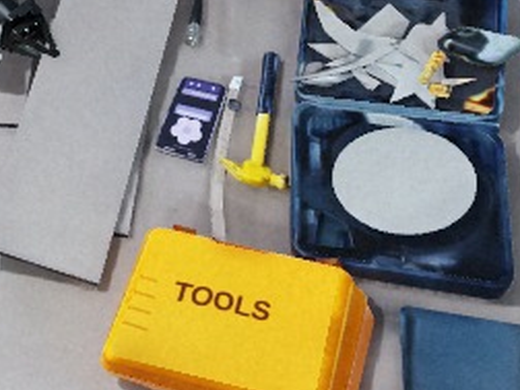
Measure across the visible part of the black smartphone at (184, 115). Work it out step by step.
Physical size: about 8.9 cm
Edges: (167, 110), (216, 126)
Apparent size = sqrt((216 - 167)^2 + (126 - 110)^2) = 52 px
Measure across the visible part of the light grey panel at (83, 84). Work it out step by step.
Physical size: about 19.9 cm
Edges: (37, 69), (148, 106)
Apparent size = sqrt((148 - 37)^2 + (106 - 69)^2) = 117 px
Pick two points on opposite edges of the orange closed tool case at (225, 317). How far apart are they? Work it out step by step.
Physical size: about 38.4 cm
Edges: (126, 286), (365, 362)
Apparent size = sqrt((365 - 126)^2 + (362 - 286)^2) = 251 px
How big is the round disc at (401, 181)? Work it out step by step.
Physical size: about 23.3 cm
Edges: (332, 181), (476, 181)
Apparent size = 476 - 332 = 144 px
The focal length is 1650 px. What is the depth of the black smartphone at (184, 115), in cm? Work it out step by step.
Depth = focal length * physical size / apparent size = 1650 * 8.9 / 52 = 282.4 cm
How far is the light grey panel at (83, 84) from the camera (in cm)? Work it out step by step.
Depth = focal length * physical size / apparent size = 1650 * 19.9 / 117 = 280.6 cm
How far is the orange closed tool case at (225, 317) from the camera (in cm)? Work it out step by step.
Depth = focal length * physical size / apparent size = 1650 * 38.4 / 251 = 252.4 cm
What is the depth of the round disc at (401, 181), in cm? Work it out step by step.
Depth = focal length * physical size / apparent size = 1650 * 23.3 / 144 = 267.0 cm
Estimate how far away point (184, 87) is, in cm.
285.2
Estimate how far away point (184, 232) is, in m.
2.59
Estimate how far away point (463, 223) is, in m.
2.66
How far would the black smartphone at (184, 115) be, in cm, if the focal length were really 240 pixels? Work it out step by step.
Depth = focal length * physical size / apparent size = 240 * 8.9 / 52 = 41.1 cm
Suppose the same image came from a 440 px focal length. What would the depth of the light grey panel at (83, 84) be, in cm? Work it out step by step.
Depth = focal length * physical size / apparent size = 440 * 19.9 / 117 = 74.8 cm
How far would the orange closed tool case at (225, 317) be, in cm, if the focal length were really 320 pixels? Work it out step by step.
Depth = focal length * physical size / apparent size = 320 * 38.4 / 251 = 49.0 cm
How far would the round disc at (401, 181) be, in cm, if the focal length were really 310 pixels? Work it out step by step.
Depth = focal length * physical size / apparent size = 310 * 23.3 / 144 = 50.2 cm
